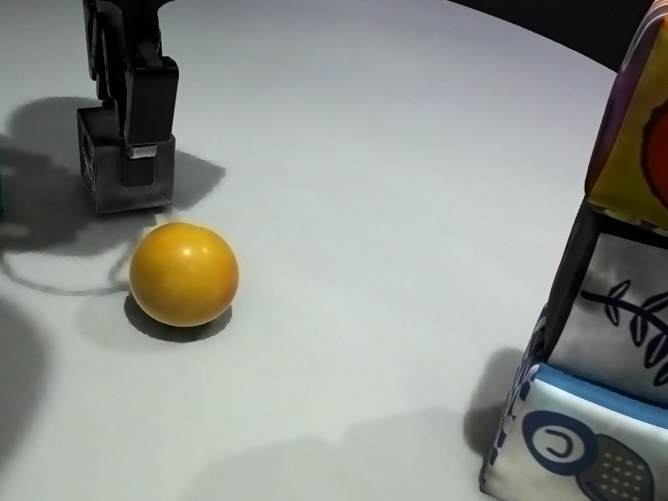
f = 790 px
Camera-wise, the patterned cube near <579, 444> or the yellow sphere near <176, 257>, which is closer? Format: JSON
=> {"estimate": "patterned cube"}
Compare the depth of pixel <623, 339> and pixel <117, 100>. Which is farther? Format: JSON
=> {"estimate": "pixel <117, 100>"}
Say the depth of pixel <255, 355>. In inches, please. Format: JSON
=> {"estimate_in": 17.8}
How much distance lies between the yellow sphere near <176, 257> and the patterned cube near <579, 444>, point to point, in inches? Format: JSON
=> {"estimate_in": 8.8}
Tell me the distance between pixel <538, 3> and pixel <117, 100>. In inches, please. Format: JSON
=> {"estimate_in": 62.2}
From this vantage point, how far off is pixel <336, 459>, in inches? Format: JSON
=> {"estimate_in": 15.8}
Depth comparison between pixel <151, 372> and pixel <538, 3>: which is farther? Format: JSON
=> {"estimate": "pixel <538, 3>"}
Range to pixel <570, 391>, in inches? Format: JSON
=> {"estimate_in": 13.9}
